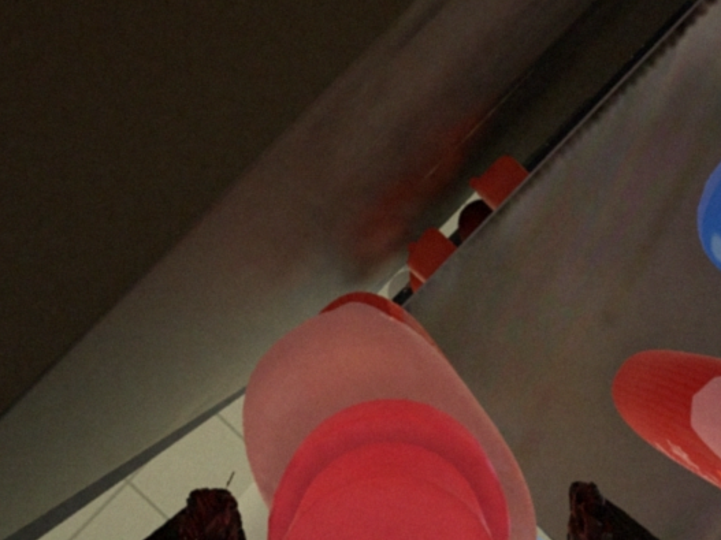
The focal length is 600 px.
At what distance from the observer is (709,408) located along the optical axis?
184 millimetres

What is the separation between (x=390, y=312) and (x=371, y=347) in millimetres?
81

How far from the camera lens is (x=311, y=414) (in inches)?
3.96

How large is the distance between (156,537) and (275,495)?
1.7cm

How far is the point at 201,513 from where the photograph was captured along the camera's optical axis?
82 mm

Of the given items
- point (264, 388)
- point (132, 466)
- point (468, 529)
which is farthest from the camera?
point (132, 466)

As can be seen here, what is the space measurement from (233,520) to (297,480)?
15 mm

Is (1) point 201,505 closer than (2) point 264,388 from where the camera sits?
Yes

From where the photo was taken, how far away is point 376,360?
0.104m

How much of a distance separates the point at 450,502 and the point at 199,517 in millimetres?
34

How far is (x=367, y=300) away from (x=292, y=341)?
88mm

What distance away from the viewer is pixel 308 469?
0.087 m

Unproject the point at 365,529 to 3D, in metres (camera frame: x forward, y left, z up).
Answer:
(0.070, -0.001, -0.031)

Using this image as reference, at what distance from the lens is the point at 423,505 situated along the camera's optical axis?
0.070 metres

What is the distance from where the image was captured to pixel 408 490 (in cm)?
7.0

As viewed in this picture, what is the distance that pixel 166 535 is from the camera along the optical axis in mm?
78

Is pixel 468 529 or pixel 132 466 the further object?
pixel 132 466

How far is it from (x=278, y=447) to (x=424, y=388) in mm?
27

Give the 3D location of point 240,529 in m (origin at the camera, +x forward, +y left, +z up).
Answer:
(0.096, 0.019, -0.042)

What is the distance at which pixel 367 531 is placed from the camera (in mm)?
70

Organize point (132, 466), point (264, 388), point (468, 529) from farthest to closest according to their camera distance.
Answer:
point (132, 466)
point (264, 388)
point (468, 529)

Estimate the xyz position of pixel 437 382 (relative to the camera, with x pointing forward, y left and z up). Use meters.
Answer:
(0.105, -0.014, -0.020)

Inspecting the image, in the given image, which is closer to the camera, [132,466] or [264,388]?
[264,388]
